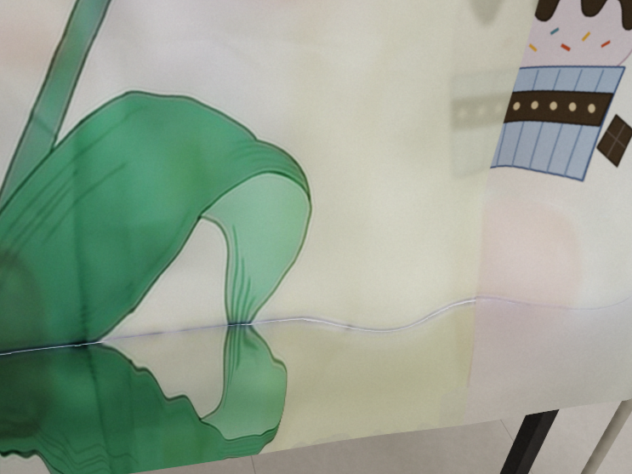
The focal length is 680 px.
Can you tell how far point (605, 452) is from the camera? 109.7 cm
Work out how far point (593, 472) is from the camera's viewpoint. 113.2 cm
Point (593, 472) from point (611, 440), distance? 8.8 cm
